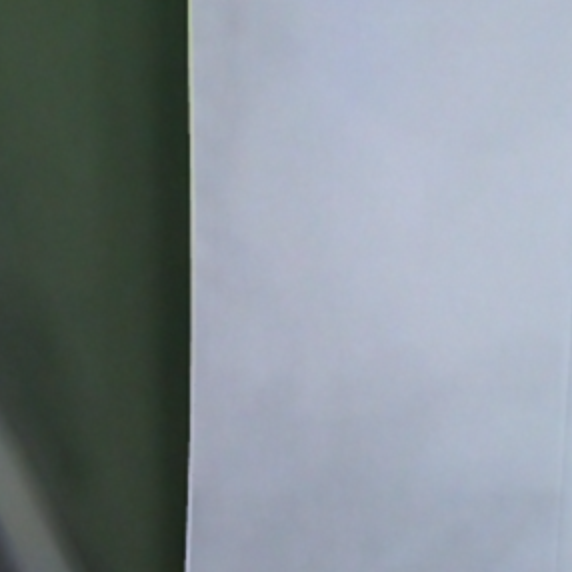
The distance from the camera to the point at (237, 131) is 10 centimeters.
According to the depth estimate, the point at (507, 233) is 10 centimeters from the camera.
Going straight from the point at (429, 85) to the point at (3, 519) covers 11 centimeters.
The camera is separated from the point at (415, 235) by 10 centimeters.
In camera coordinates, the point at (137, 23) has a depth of 16 centimeters.
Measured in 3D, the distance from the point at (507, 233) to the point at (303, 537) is 3 centimeters.
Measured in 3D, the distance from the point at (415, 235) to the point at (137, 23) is 7 centimeters.
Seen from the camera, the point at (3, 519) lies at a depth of 19 centimeters.
